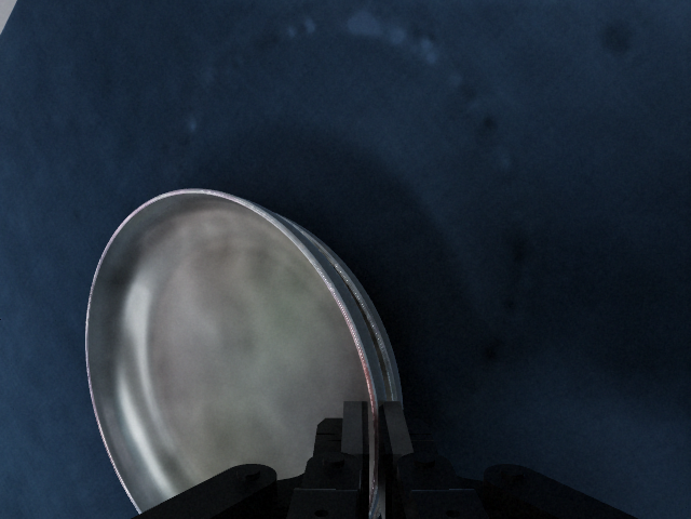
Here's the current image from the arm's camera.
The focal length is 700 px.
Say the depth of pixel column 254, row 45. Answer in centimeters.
24.5 cm
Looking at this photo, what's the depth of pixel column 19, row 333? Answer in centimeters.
34.2 cm
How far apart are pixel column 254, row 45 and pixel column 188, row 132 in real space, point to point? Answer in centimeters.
4.4 cm
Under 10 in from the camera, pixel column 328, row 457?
yes
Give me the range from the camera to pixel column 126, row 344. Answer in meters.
0.274 m
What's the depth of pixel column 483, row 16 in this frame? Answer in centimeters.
20.1 cm
